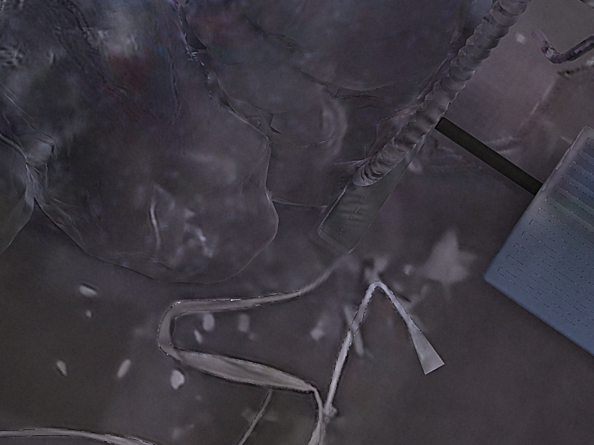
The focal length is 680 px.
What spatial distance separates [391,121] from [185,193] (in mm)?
193

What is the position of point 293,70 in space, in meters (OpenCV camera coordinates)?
(-0.003, -0.115, 0.515)

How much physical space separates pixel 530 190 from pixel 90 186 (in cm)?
49.6

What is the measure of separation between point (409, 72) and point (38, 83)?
270 millimetres

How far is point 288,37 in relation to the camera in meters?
0.479

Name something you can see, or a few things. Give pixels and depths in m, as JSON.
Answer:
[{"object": "grey strip", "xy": [202, 361], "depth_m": 0.740}, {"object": "short strip", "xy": [424, 355], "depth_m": 0.769}, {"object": "dark grey bag", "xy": [85, 42], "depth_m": 0.487}]

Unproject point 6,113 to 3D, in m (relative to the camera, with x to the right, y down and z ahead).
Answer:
(-0.239, -0.089, 0.559)

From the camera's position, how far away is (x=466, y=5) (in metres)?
0.474

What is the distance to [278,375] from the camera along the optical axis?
2.445 feet

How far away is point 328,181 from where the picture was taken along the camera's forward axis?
2.263 feet

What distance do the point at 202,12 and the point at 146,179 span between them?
155mm

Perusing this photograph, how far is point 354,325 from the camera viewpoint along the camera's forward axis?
0.768 meters

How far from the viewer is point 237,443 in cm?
72.3

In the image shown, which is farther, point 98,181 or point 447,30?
point 98,181

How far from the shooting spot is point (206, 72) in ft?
1.876

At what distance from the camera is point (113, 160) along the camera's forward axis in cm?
54.5

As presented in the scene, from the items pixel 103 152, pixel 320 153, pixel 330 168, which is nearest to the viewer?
pixel 103 152

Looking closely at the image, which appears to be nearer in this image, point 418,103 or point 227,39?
point 227,39
